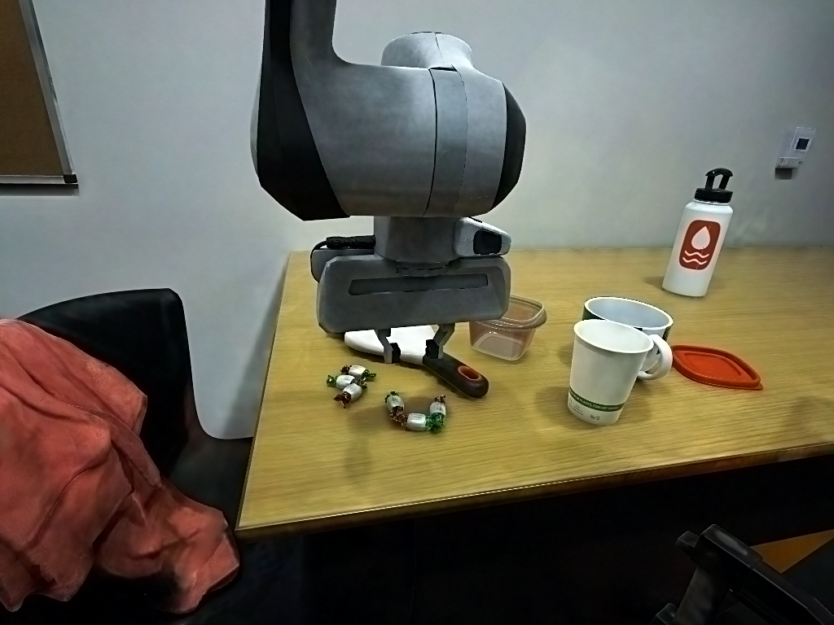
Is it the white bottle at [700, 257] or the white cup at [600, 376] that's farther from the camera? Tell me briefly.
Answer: Farther: the white bottle
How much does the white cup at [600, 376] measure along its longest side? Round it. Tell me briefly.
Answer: It comes to about 13cm.
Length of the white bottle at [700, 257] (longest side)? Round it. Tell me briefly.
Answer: Around 21cm long.
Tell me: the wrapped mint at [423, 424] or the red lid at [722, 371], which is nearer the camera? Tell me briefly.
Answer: The wrapped mint is closer.
